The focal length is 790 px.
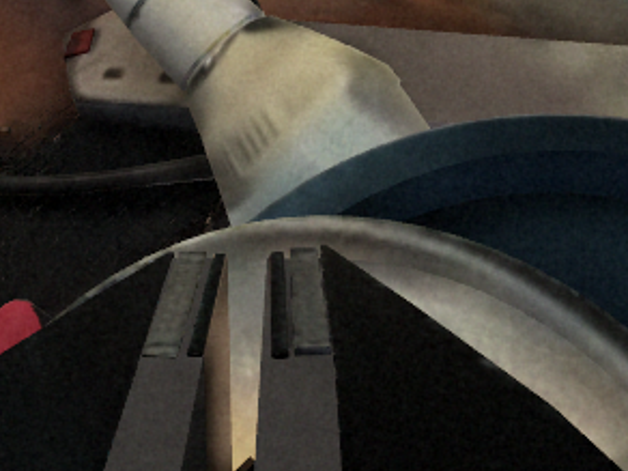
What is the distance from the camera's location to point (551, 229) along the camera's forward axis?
0.153m

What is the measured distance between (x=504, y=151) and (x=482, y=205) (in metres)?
0.013

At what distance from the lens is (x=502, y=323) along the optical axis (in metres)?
0.130

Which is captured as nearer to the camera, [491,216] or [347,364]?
[347,364]

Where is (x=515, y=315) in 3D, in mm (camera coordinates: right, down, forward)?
(33, 13, 131)

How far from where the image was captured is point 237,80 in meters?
0.223

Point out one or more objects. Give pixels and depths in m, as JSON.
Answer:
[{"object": "white lamp", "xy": [211, 48], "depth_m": 0.230}]

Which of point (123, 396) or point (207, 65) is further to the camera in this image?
point (207, 65)

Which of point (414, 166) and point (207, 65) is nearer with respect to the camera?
point (414, 166)

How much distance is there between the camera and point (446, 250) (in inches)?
5.18

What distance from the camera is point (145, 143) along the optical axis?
11.91 inches

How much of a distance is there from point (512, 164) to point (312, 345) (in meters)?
0.097

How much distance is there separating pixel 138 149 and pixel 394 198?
17.7 centimetres

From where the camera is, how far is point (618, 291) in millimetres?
148

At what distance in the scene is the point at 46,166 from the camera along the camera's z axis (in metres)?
0.288

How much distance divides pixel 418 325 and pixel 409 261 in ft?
0.223

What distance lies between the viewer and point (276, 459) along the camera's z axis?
51mm

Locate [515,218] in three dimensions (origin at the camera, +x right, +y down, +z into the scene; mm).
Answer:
(39, -4, 154)
